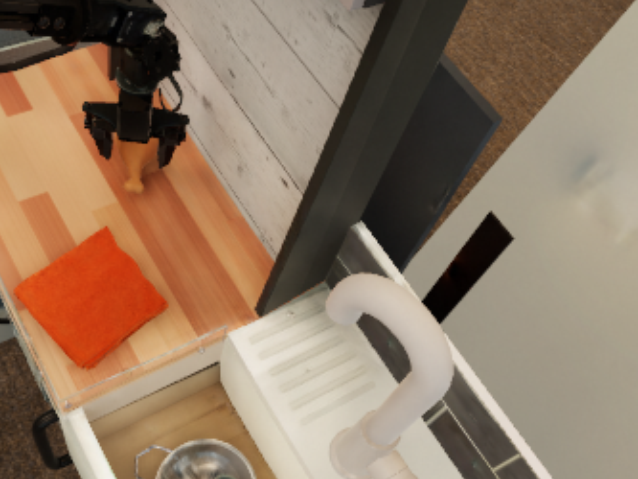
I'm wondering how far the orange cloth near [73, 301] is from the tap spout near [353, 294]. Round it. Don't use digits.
Twelve inches.
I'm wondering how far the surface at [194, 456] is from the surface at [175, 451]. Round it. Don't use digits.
One inch.
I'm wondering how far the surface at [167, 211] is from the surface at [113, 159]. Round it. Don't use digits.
Three inches.
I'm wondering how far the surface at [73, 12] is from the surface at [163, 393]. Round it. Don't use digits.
Fourteen inches.
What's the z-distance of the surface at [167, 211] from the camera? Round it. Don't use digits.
Twenty-eight inches.
